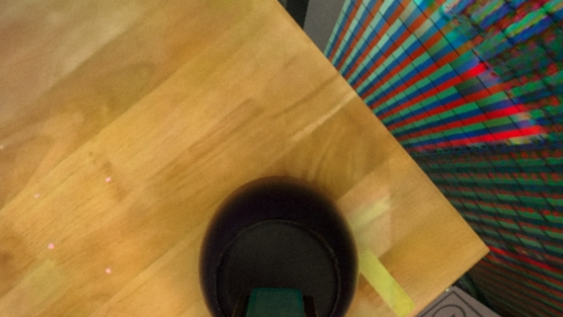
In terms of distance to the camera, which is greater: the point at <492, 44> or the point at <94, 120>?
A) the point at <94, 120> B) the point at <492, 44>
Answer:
B
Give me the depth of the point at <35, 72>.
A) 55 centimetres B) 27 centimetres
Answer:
B
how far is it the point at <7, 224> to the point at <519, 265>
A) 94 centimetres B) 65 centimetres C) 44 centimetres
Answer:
A
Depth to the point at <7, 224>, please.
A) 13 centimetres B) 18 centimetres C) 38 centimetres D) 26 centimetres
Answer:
D
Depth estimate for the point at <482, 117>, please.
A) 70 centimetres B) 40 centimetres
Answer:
B
